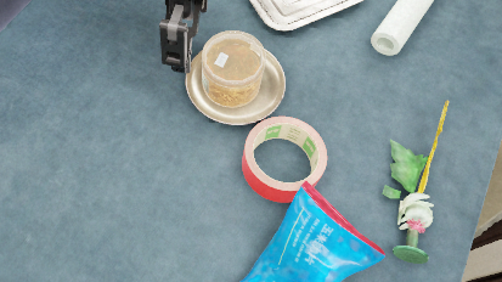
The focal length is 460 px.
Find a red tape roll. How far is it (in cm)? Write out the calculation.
Pixel: (288, 124)
Edges: (263, 197), (302, 121)
Size in pixels = √((302 − 263)² + (197 − 121)²) = 85 px
Physical size ≈ 10.7 cm
Depth = focal length × physical size / size in pixels = 460 × 10.7 / 85 = 57.9 cm
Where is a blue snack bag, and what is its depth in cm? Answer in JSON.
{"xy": [330, 243], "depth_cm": 48.5}
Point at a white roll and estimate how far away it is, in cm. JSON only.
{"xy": [393, 29], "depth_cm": 64.6}
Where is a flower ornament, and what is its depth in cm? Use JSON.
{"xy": [406, 173], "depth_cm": 57.8}
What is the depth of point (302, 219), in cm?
50.3
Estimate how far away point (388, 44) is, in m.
0.675
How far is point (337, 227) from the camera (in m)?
0.495
